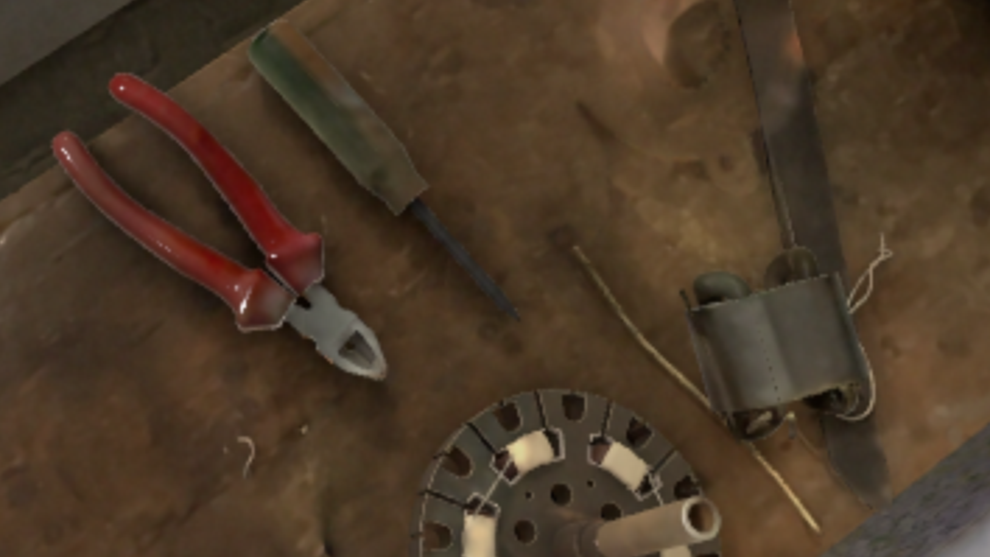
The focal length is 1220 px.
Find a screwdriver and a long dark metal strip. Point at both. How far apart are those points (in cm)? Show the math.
Screwdriver: pixel (297, 85), depth: about 52.7 cm
Long dark metal strip: pixel (784, 99), depth: about 56.8 cm
Difference in the image plane: about 22.4 cm
Depth difference = 56.8 - 52.7 = 4.1 cm
Total distance = sqrt(difference in the image plane^2 + depth difference^2) = sqrt(22.4^2 + 4.1^2) = 22.8 cm
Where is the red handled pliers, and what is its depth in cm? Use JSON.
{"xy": [269, 300], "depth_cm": 50.8}
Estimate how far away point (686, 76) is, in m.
0.568
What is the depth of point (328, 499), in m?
0.521
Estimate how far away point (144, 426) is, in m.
0.519
